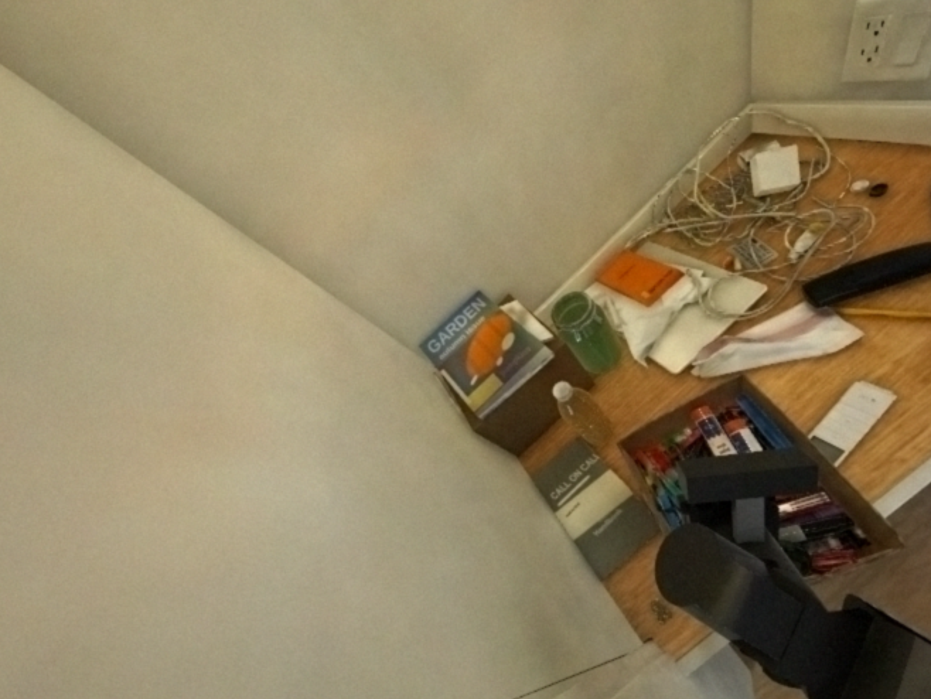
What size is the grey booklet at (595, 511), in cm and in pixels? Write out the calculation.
True size: about 20.6 cm
Opposite edges: (551, 459), (632, 554)
Apparent size = sqrt((632 - 551)^2 + (554 - 459)^2) = 125 px
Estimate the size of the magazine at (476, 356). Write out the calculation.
True size: about 16.8 cm
Opposite edges: (449, 381), (517, 322)
Apparent size = sqrt((517 - 449)^2 + (381 - 322)^2) = 90 px
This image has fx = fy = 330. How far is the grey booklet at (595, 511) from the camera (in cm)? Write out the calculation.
Depth = focal length * true size / apparent size = 330 * 20.6 / 125 = 54.4 cm
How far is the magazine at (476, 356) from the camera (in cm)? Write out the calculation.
Depth = focal length * true size / apparent size = 330 * 16.8 / 90 = 61.6 cm
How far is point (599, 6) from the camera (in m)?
0.50
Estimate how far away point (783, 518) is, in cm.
39.9
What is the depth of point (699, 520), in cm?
31.1
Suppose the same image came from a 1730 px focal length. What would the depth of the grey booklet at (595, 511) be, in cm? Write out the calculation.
Depth = focal length * true size / apparent size = 1730 * 20.6 / 125 = 285.1 cm
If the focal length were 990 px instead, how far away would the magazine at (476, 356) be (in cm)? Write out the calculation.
Depth = focal length * true size / apparent size = 990 * 16.8 / 90 = 184.8 cm
